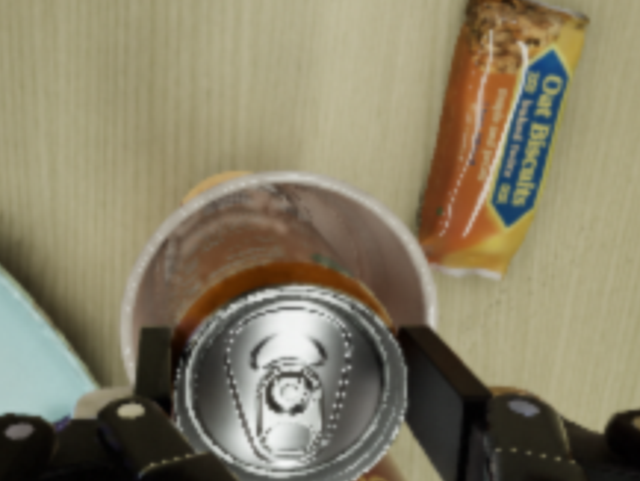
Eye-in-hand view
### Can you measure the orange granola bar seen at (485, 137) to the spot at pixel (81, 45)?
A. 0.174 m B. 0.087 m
A

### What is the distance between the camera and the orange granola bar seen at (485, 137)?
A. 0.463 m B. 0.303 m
B

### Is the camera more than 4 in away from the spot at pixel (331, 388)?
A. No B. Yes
B

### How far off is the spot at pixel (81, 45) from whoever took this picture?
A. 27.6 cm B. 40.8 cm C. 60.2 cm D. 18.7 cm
A

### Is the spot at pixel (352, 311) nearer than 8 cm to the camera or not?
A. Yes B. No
B

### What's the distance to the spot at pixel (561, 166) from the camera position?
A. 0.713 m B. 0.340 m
B

